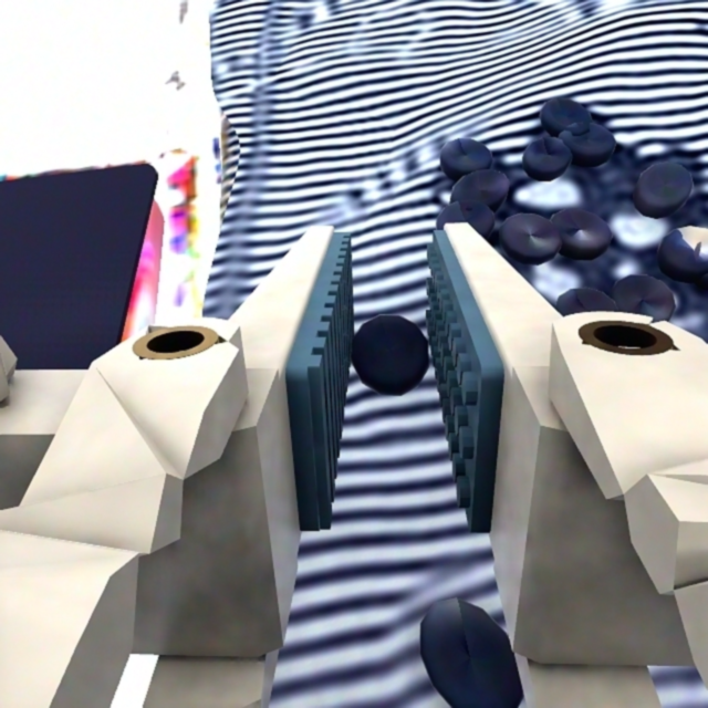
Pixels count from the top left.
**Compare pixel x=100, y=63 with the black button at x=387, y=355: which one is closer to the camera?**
the black button at x=387, y=355

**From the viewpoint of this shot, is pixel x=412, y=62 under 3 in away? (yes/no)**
no

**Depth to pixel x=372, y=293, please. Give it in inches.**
~5.5 in

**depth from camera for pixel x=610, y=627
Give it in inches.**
~1.7 in

